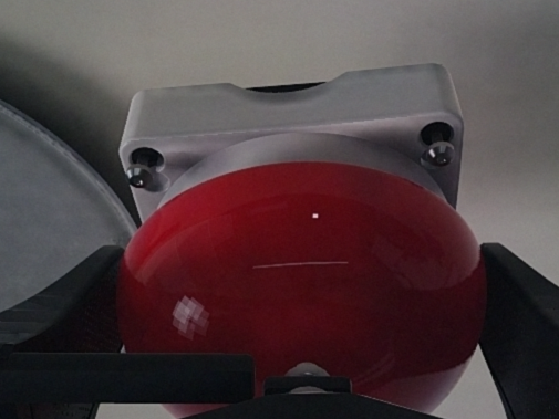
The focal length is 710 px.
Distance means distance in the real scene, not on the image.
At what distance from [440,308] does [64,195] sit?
17.5 cm

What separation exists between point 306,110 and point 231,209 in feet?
0.12

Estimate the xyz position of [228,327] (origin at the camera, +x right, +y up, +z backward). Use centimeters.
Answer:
(-1.0, -2.4, -14.2)

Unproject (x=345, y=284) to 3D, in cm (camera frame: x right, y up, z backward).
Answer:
(1.3, -1.5, -13.8)

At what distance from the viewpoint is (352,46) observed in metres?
0.23

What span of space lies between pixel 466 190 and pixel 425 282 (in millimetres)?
135

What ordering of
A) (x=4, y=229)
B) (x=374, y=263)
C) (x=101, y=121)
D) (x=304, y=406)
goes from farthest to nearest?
(x=4, y=229)
(x=101, y=121)
(x=374, y=263)
(x=304, y=406)

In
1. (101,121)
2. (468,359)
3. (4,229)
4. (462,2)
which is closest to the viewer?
(468,359)

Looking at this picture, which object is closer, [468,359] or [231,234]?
[231,234]

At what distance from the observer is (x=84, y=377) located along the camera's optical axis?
11.4 cm

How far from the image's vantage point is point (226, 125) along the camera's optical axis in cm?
16.5

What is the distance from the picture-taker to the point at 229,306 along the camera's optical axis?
14.1cm

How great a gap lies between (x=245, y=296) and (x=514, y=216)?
0.17 metres

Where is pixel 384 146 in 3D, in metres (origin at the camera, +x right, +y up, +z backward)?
(0.025, 0.015, -0.165)

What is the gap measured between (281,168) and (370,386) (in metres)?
0.05

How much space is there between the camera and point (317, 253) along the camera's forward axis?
0.14m

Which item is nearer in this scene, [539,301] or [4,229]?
[539,301]

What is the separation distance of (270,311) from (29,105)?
150 mm

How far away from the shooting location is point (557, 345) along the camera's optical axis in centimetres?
13.1

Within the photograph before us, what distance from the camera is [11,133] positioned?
0.25 metres

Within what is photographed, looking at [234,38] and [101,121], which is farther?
[101,121]

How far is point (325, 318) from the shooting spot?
0.14 meters

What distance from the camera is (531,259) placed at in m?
0.30
